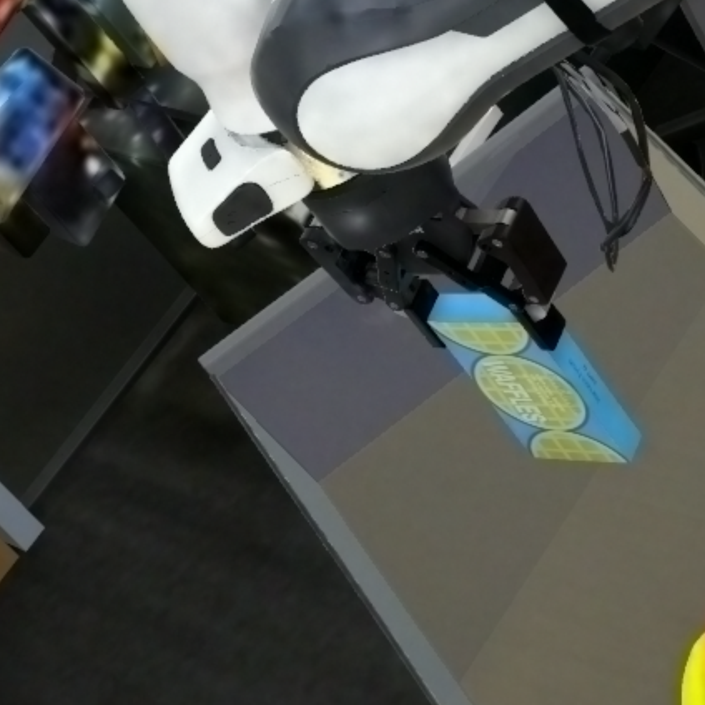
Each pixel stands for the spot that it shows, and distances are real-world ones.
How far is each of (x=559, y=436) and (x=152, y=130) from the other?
1740mm

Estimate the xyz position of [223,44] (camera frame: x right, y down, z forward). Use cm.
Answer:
(-6.0, -14.5, 119.5)

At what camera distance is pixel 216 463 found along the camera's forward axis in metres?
3.308

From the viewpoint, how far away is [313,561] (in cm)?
309.6

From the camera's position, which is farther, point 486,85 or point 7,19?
point 7,19

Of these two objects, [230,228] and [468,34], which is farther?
[230,228]

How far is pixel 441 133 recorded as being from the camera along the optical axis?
1117 millimetres

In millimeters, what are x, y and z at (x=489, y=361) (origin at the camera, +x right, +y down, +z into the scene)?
(76, 5, 1413)

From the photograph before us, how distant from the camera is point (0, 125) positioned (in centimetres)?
300.8

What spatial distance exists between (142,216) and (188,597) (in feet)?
1.654

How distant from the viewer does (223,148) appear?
127.4 centimetres

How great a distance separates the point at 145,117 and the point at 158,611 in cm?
61.6

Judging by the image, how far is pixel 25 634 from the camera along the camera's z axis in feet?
10.785

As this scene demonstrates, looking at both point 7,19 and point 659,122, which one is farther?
point 659,122

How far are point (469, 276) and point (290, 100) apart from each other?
0.816 ft

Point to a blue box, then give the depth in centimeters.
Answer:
[486,341], 139.5 centimeters

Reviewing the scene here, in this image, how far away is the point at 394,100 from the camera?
1.096 meters

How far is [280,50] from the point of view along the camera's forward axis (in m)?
1.102
